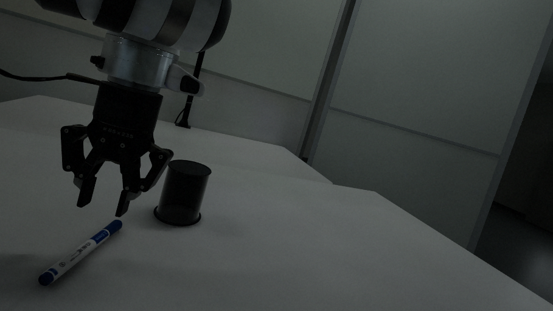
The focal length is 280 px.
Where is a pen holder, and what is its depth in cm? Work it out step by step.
Pixel: (188, 202)
Edges: (174, 225), (189, 160)
Size in the image = √((189 − 174)² + (225 − 160)²) = 67 px
Actual size ≈ 12.7 cm
Depth = focal length × actual size / size in the image = 280 × 12.7 / 67 = 53.1 cm
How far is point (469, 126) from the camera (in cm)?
141.8
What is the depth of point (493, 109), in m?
1.377
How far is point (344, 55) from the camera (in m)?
1.732
